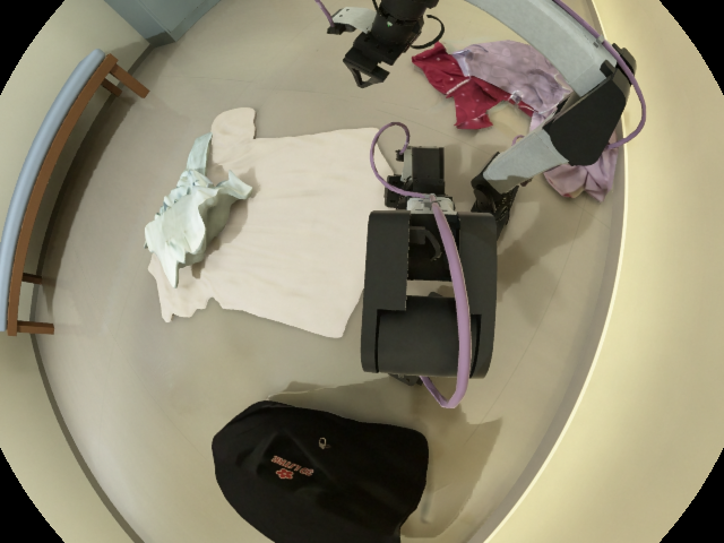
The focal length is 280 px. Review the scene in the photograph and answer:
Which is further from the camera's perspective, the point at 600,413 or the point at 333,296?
the point at 333,296

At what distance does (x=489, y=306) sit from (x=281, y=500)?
0.412 m

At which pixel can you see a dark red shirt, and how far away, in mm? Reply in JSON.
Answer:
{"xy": [438, 69], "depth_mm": 662}

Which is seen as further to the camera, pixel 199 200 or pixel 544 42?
pixel 199 200

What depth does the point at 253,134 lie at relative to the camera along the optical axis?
0.769m

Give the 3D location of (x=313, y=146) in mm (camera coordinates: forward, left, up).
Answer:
(709, 134, 347)

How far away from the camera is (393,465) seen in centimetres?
44.1

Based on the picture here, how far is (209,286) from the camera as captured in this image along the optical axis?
0.714 meters

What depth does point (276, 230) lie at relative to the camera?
693mm

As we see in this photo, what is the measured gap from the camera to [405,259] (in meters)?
0.184

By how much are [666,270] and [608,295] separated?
0.616 ft

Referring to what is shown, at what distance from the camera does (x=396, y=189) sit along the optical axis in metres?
0.384

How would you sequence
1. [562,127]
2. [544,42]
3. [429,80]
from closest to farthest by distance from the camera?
[544,42] → [562,127] → [429,80]

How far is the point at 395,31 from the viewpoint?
10.42 inches

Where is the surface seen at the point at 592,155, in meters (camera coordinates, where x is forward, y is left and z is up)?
(0.199, -0.238, 0.120)

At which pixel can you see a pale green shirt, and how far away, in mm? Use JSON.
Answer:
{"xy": [166, 235], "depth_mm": 660}

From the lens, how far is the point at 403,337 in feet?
0.588

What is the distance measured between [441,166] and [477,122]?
0.344 meters

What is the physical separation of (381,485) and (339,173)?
0.701 metres
